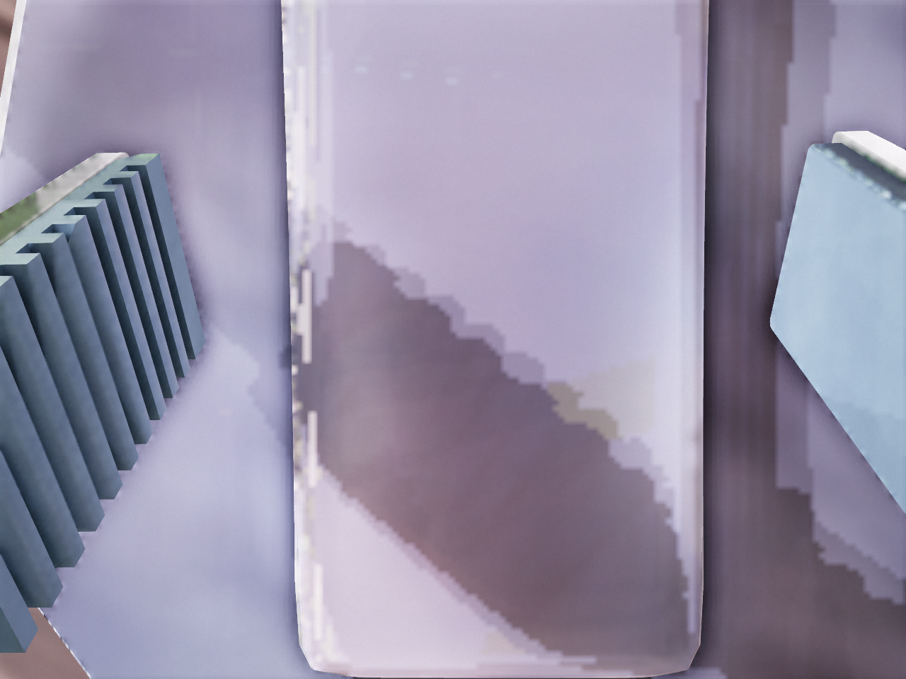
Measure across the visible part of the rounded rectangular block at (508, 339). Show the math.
Physical size ≈ 5.1 cm
Edges: (291, 339), (703, 339)
Apparent size = 703 - 291 = 412 px
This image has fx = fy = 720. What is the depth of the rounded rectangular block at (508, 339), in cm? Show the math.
Distance from the camera = focal length * physical size / apparent size = 720 * 5.1 / 412 = 8.9 cm
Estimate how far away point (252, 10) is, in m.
0.099
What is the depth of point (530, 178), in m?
0.088
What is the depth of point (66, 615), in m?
0.105
